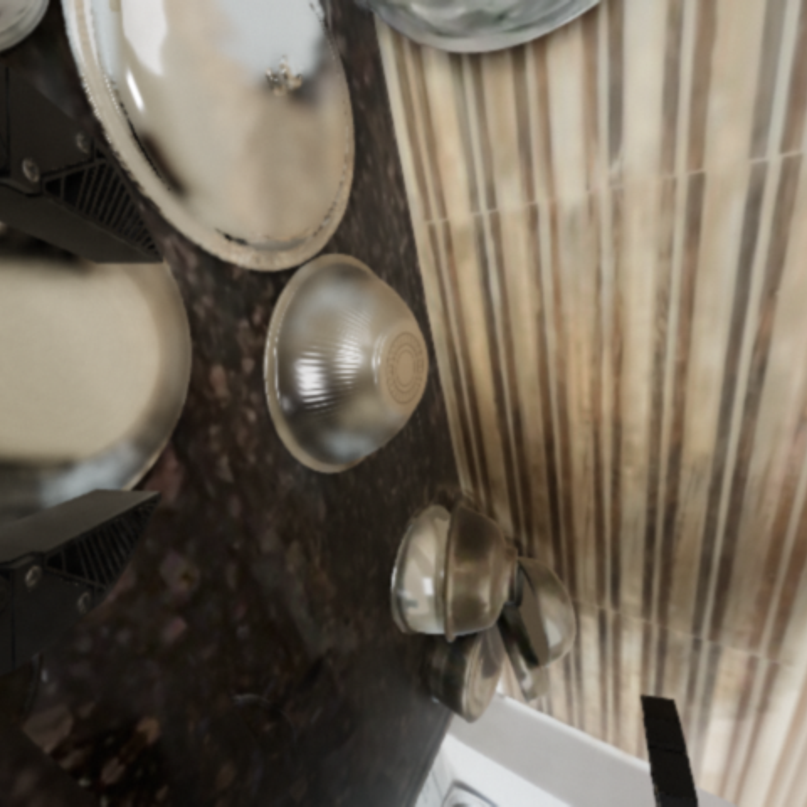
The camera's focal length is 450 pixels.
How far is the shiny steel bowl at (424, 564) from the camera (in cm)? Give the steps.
Actual span ≈ 13.7 cm
Edge pixels: (415, 633), (422, 509)
Apparent span = √((422 - 415)² + (633 - 509)²) = 124 px
Distance from the camera = focal length · actual span / apparent span = 450 · 13.7 / 124 = 49.7 cm
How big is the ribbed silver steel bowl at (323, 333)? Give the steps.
Actual span ≈ 14.3 cm
Edge pixels: (274, 426), (401, 298)
Apparent span = √((401 - 274)² + (426 - 298)²) = 180 px
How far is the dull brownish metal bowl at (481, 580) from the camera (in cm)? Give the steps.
Actual span ≈ 12.3 cm
Edge pixels: (477, 631), (483, 514)
Apparent span = √((483 - 477)² + (631 - 514)²) = 117 px
Distance from the camera = focal length · actual span / apparent span = 450 · 12.3 / 117 = 47.3 cm
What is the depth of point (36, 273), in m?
0.16
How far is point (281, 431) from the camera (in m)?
0.34
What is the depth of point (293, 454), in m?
0.35
